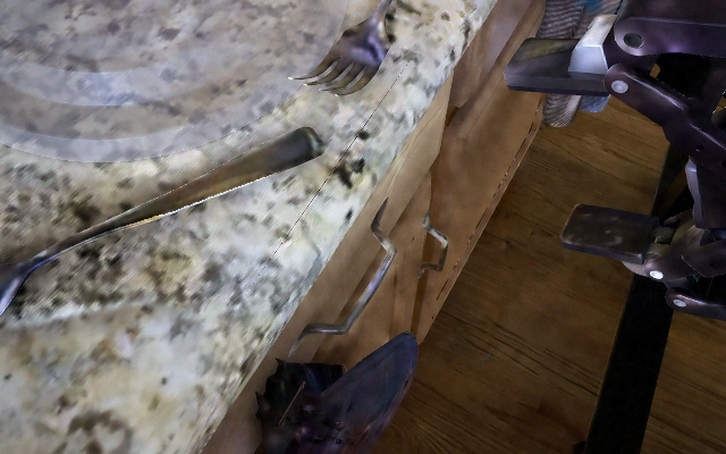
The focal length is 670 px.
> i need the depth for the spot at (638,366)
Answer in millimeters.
1107
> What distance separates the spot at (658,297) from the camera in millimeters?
1163
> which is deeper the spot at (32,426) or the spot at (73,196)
spot at (73,196)
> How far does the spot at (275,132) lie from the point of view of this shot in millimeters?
309
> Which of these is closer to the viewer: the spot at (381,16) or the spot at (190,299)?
spot at (190,299)
